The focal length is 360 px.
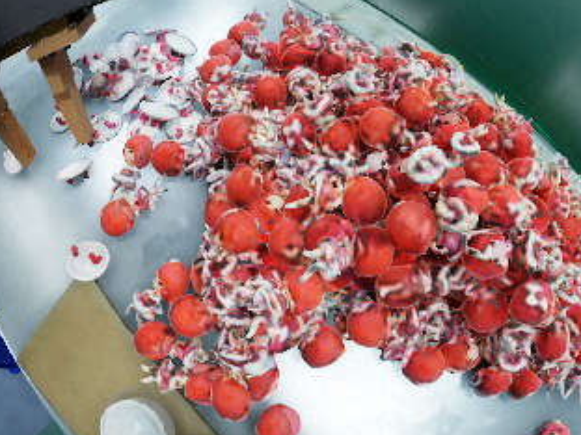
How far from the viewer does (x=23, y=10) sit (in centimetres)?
10.1

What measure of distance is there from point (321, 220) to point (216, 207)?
0.06 m

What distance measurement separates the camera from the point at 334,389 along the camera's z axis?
160mm

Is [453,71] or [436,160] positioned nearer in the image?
[436,160]

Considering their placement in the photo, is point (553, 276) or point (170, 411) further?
point (170, 411)

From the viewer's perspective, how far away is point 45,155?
0.20 m

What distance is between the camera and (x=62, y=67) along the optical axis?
14.2 centimetres

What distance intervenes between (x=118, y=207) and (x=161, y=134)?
59mm

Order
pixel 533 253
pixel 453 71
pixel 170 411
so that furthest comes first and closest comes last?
pixel 453 71, pixel 170 411, pixel 533 253

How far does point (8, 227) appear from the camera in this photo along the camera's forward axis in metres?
0.19

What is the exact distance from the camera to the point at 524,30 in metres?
0.26

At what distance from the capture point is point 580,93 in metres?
0.24

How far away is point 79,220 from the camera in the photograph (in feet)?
0.62

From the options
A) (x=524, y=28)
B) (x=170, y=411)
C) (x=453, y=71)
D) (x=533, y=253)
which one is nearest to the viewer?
(x=533, y=253)

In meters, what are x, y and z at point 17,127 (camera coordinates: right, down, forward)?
(-0.155, -0.055, 0.158)

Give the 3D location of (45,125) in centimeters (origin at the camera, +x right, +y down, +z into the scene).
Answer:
(-17.8, -7.1, 21.4)

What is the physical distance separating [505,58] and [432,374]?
25.9 centimetres

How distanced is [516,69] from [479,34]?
1.76 inches

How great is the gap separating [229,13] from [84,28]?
146 mm

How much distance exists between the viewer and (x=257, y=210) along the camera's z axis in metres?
0.16

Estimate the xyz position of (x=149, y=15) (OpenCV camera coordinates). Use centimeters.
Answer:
(-11.6, -17.1, 25.1)

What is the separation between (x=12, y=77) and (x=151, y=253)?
23.5 cm

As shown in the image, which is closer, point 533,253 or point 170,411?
point 533,253
